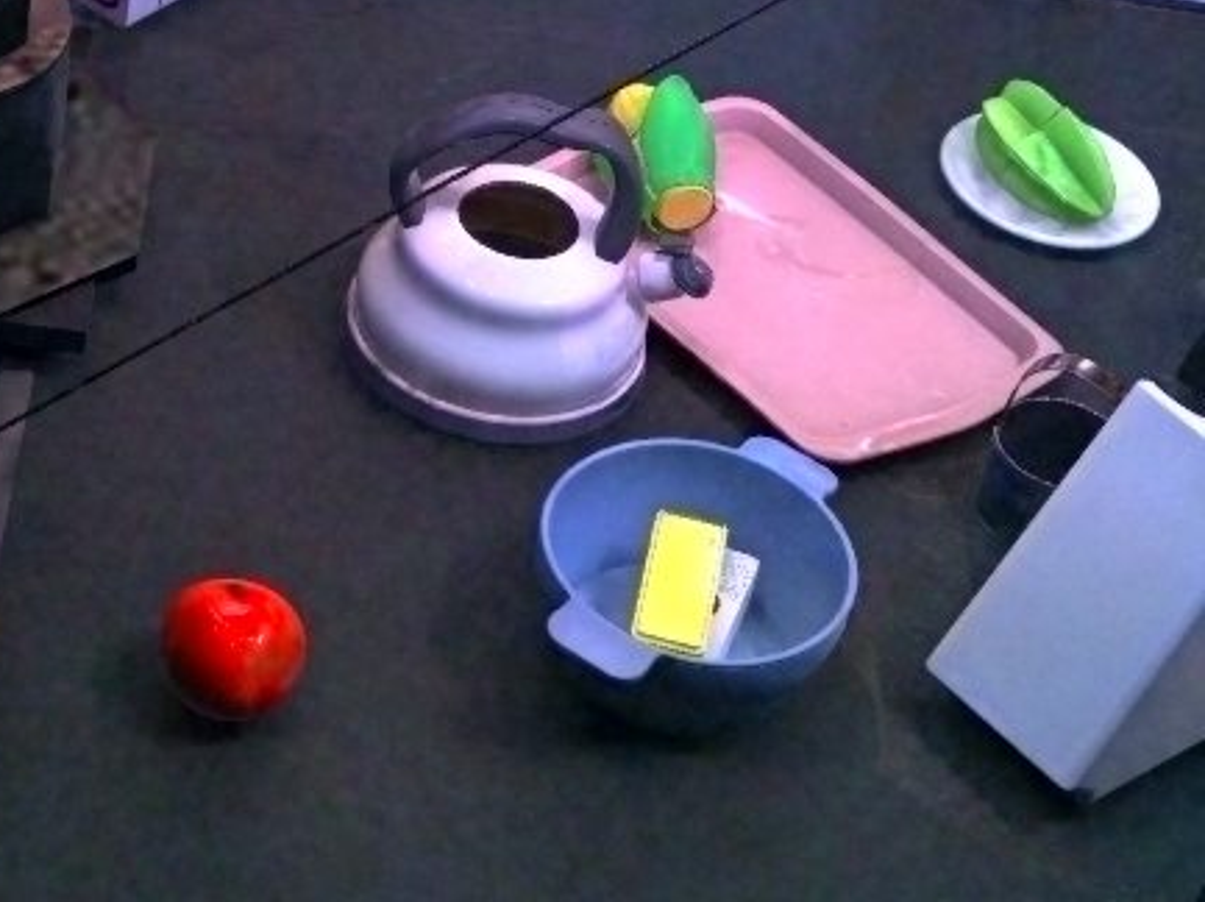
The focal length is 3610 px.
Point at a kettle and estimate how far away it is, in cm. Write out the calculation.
Position in the image: (541, 279)
Edges: (370, 391), (631, 247)
Size in pixels = sqrt((631 - 370)^2 + (391 - 247)^2) = 298 px
Physical size ≈ 12.0 cm
Depth = focal length * physical size / size in pixels = 3610 * 12.0 / 298 = 145.4 cm
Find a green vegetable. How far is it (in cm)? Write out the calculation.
Position in the image: (1033, 146)
Edges: (987, 100), (1104, 216)
Size in pixels = sqrt((1104 - 987)^2 + (216 - 100)^2) = 165 px
Physical size ≈ 7.5 cm
Depth = focal length * physical size / size in pixels = 3610 * 7.5 / 165 = 164.1 cm
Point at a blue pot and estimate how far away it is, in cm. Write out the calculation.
Position in the image: (691, 474)
Edges: (540, 592), (856, 584)
Size in pixels = sqrt((856 - 540)^2 + (592 - 584)^2) = 316 px
Physical size ≈ 12.0 cm
Depth = focal length * physical size / size in pixels = 3610 * 12.0 / 316 = 137.1 cm
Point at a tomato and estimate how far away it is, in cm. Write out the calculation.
Position in the image: (251, 641)
Edges: (158, 650), (306, 650)
Size in pixels = 306 - 158 = 148 px
Physical size ≈ 5.3 cm
Depth = focal length * physical size / size in pixels = 3610 * 5.3 / 148 = 129.3 cm
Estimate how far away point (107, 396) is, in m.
1.447
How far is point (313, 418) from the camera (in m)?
1.453
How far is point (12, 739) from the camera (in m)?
1.294
